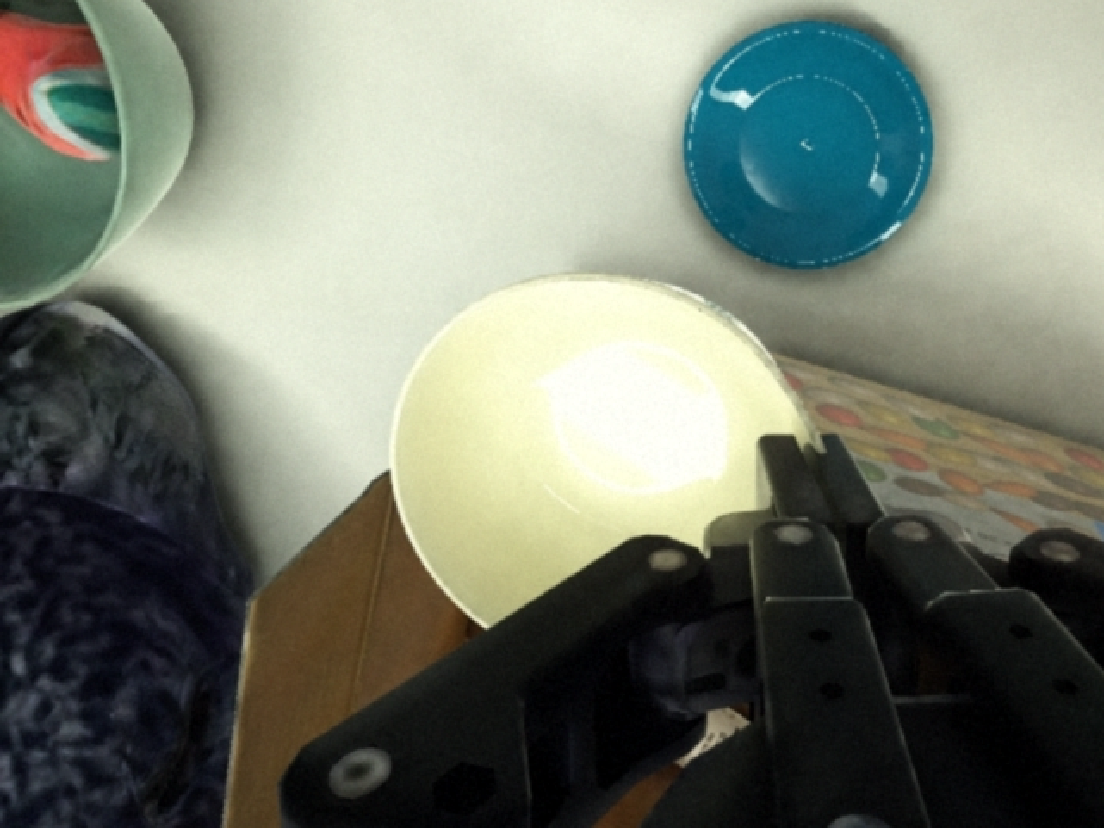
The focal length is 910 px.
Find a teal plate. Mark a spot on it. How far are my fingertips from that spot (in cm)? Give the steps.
Where the fingertips would meet: at (794, 481), depth: about 17.2 cm
Teal plate: at (806, 152), depth: about 37.4 cm
Ahead = object depth - fingertip depth = 37.4 - 17.2 = 20.2 cm
Right of the fingertips: about 3.5 cm
Down from the fingertips: about -10.2 cm
Total distance = sqrt(ahead^2 + right^2 + down^2) = sqrt(20.2^2 + 3.5^2 + (-10.2)^2) = 22.9 cm
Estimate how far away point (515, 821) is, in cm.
7.9
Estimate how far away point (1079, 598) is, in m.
0.12
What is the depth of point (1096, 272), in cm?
37.1
